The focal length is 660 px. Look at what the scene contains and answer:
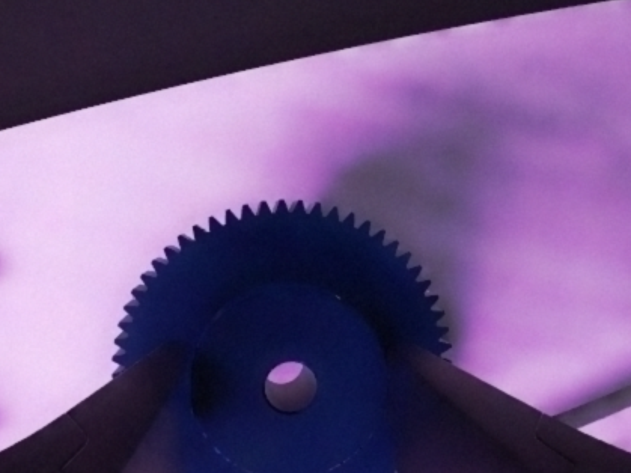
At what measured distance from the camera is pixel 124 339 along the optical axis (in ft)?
0.372

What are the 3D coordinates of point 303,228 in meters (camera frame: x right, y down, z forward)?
(-0.002, -0.001, 0.117)

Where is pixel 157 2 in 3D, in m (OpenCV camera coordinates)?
(-0.042, -0.064, 0.168)

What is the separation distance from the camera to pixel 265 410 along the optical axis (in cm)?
10.6

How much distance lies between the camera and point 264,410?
0.106m

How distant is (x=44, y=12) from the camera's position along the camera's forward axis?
0.164 metres

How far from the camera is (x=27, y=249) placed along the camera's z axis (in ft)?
0.519

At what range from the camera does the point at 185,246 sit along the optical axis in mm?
114

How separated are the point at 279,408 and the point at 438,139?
0.303ft

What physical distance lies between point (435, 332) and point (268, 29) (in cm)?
9.6

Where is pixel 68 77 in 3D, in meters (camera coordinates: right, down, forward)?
(-0.066, -0.043, 0.165)

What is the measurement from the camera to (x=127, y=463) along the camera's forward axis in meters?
0.063

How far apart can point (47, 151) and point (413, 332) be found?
0.103 m

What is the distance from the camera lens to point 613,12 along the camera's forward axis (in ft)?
0.587

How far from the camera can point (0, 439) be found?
15.8cm

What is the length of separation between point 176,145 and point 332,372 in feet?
0.266

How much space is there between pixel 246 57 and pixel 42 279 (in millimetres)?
80
